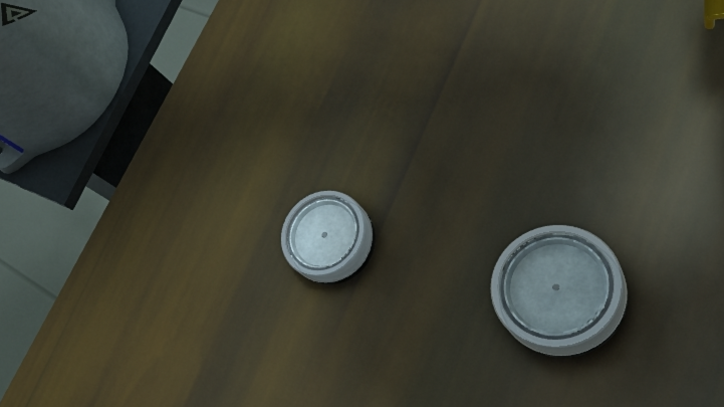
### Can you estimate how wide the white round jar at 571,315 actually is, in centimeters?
7.0

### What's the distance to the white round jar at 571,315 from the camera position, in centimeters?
50.5

